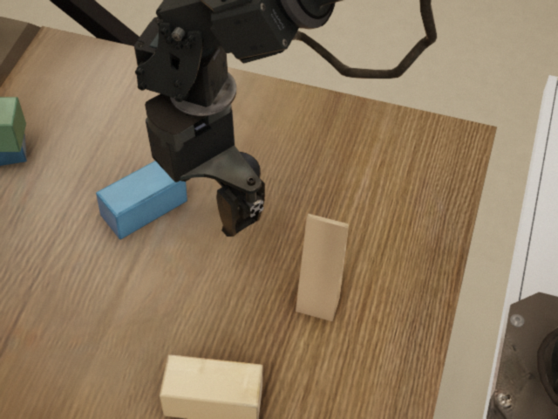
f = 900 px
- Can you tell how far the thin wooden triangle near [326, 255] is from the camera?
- 23.5 inches
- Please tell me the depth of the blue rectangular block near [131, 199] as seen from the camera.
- 26.2 inches
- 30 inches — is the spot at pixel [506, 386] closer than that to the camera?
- yes
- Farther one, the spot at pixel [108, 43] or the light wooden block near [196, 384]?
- the spot at pixel [108, 43]
